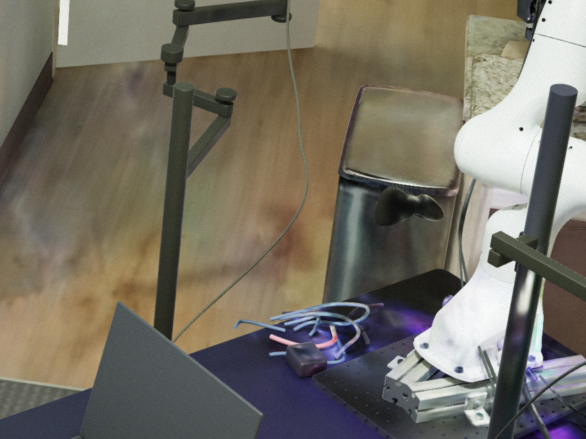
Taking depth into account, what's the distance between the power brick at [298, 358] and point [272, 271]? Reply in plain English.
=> As the crow flies, the power brick at [298, 358] to point [272, 271] is 5.7 ft.
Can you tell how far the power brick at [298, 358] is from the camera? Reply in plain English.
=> From the viewpoint of this photo, the power brick at [298, 358] is 9.9 ft away.
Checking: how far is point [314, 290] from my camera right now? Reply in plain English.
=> Relative to the camera, point [314, 290] sits at a depth of 15.4 ft.
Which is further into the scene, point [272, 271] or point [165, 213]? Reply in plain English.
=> Of the two, point [272, 271] and point [165, 213], the farther is point [272, 271].
